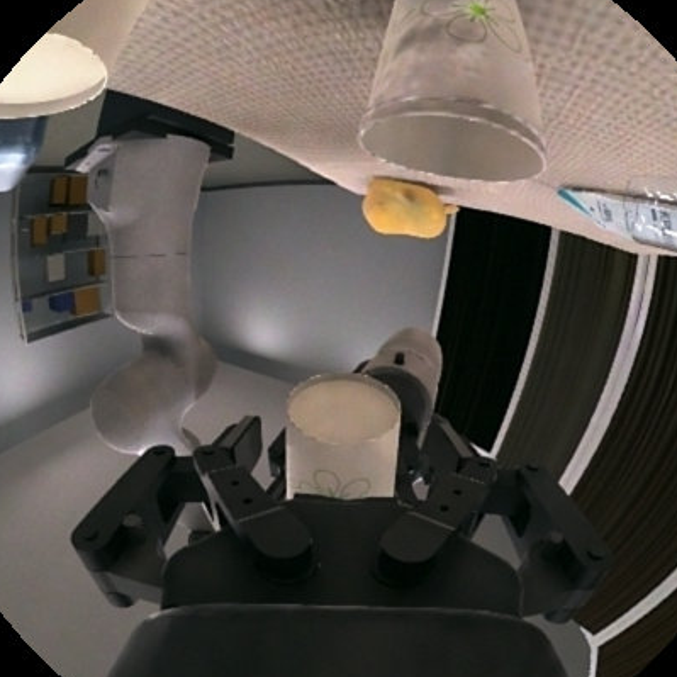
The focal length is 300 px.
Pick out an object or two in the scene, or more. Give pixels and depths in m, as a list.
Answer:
- white paper cup [475,58]: 0.053 m
- clear plastic water bottle [654,197]: 0.123 m

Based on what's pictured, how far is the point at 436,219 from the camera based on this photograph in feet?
1.566

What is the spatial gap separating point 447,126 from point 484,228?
131.8 cm

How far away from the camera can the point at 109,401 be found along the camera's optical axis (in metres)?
0.271

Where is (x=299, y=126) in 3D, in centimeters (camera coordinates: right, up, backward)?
(-4.4, 23.0, -26.9)

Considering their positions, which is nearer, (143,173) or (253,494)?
(253,494)

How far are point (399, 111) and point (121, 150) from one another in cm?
33.2

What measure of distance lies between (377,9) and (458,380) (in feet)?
4.936

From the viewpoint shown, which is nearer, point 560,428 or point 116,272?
point 116,272

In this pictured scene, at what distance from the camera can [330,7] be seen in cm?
8.4

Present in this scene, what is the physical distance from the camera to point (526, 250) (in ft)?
3.486

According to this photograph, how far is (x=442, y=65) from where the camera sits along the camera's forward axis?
0.186 feet

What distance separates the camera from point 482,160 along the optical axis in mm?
110

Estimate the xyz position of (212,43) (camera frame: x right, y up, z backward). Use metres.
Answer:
(-0.078, 0.180, -0.108)

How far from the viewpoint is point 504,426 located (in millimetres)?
1218

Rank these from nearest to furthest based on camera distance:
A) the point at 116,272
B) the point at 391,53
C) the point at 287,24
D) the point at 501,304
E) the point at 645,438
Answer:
1. the point at 391,53
2. the point at 287,24
3. the point at 116,272
4. the point at 645,438
5. the point at 501,304

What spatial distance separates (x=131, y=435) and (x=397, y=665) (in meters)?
0.371

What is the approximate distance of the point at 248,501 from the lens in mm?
67
